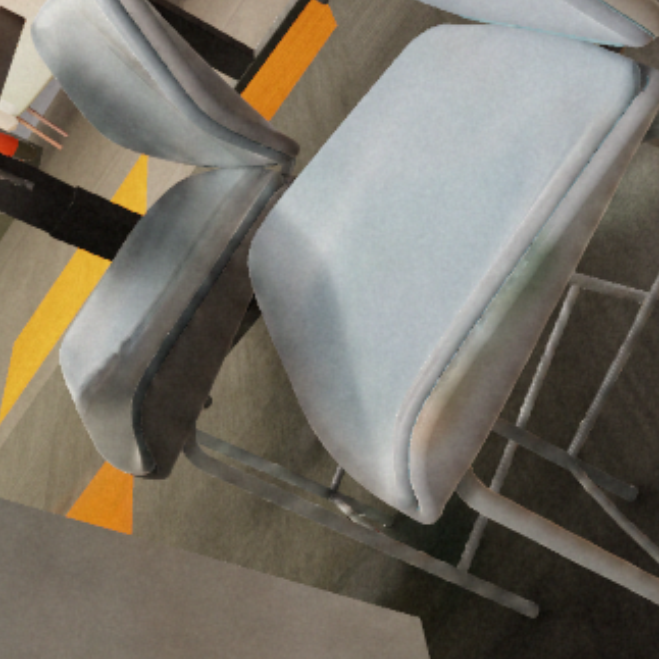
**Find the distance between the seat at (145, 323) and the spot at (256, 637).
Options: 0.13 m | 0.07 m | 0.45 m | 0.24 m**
0.45 m

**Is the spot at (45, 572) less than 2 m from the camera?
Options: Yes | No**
Yes

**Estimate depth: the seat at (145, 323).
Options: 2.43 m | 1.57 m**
1.57 m

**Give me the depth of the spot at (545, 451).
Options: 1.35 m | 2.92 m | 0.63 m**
1.35 m

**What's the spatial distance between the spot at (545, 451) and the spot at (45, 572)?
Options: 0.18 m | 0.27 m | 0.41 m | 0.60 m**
0.60 m

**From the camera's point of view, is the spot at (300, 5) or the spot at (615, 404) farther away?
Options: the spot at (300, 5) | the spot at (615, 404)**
the spot at (300, 5)

